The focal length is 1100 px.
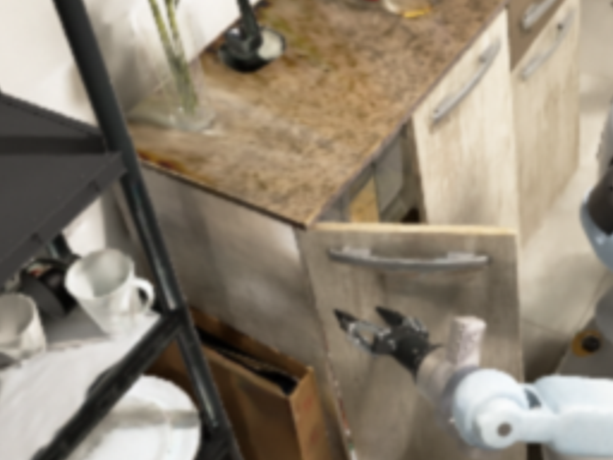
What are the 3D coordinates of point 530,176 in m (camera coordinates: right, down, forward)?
(0.503, -0.121, 2.438)

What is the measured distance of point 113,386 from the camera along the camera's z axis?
1.636 metres

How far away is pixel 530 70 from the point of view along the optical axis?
2.191 metres

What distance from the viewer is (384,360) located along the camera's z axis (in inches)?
74.11

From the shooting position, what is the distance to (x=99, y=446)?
6.328ft

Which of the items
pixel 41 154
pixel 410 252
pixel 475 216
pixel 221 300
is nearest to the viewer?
pixel 41 154

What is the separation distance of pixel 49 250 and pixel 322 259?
1.473 ft

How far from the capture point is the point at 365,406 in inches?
78.64

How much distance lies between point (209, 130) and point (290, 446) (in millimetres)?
598

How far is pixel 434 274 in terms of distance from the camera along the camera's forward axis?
1.689m

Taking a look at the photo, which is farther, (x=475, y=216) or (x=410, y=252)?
(x=475, y=216)

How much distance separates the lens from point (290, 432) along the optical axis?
1967 mm

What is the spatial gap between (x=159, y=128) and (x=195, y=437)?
0.528 m

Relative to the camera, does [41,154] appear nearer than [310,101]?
Yes

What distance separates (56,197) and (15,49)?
0.320 m

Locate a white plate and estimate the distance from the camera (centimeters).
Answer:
[180,451], 189.6 centimeters

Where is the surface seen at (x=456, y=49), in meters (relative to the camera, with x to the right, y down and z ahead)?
(0.261, -0.315, 1.890)

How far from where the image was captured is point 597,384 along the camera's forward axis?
4.581 feet
